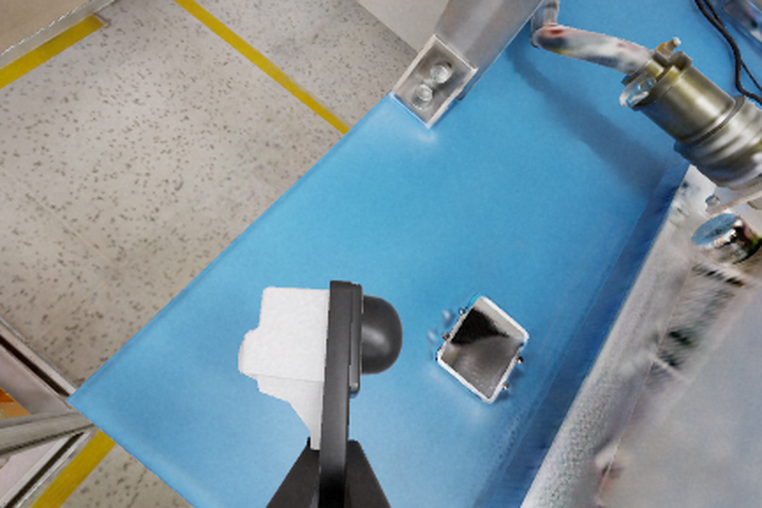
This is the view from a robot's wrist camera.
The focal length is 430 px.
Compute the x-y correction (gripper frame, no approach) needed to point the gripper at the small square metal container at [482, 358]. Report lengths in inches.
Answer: right by 3.7 inches, down by 3.1 inches
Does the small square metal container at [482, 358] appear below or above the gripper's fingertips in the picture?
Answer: above
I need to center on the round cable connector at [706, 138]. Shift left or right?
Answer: right
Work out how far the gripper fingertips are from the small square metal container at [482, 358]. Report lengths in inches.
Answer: 8.3 inches
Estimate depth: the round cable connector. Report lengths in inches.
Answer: 10.0 inches
